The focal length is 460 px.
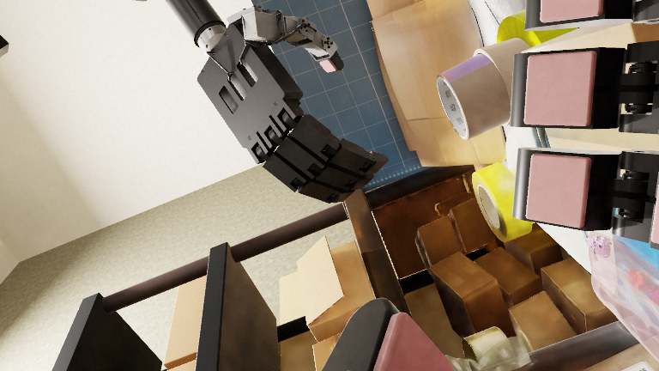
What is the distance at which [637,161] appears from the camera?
0.482 ft

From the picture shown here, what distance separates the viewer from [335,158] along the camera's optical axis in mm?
594

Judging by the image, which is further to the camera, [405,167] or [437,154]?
[405,167]

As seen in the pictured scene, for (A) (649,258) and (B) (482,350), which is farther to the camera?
(B) (482,350)

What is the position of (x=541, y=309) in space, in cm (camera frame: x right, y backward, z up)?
(30.9, -67.2, -18.1)

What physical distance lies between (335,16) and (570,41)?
57.9 cm

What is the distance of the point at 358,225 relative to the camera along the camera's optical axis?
899 mm

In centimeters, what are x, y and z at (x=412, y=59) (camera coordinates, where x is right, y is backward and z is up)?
(14.7, -81.9, 22.3)

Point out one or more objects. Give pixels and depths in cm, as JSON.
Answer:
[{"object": "tape roll", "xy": [474, 86], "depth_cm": 49.7}]

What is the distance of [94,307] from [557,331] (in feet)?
2.969

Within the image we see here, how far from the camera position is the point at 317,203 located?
5.664ft

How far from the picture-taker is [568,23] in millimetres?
149

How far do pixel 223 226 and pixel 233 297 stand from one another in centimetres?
96.8

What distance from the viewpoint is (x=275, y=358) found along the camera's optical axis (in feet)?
3.368

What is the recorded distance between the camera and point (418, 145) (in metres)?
0.931

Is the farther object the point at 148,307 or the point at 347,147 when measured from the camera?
the point at 148,307

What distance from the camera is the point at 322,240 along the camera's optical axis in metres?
0.775

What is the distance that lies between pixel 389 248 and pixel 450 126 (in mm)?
336
